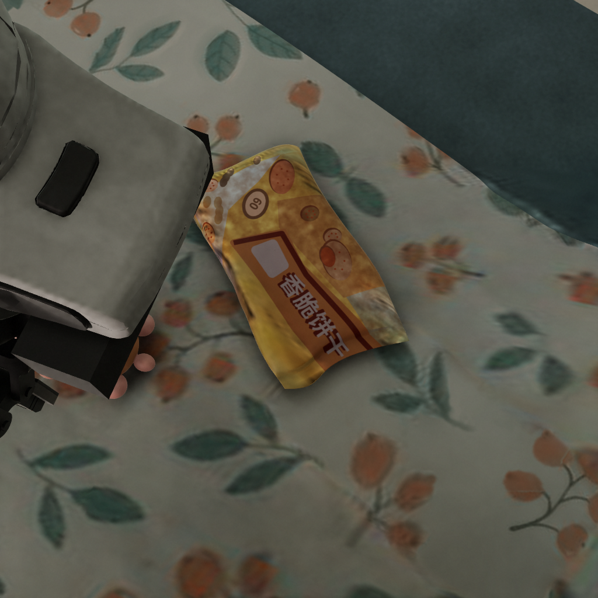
From where the picture was taken, the yellow snack packet at 306,252 is about 43 cm away.
From where the picture was taken, the point at 565,75 is about 51 cm away.
From where the picture was taken, the point at 148,523 is about 38 cm away.
From where the picture was taken, the point at 438,159 is about 48 cm away.
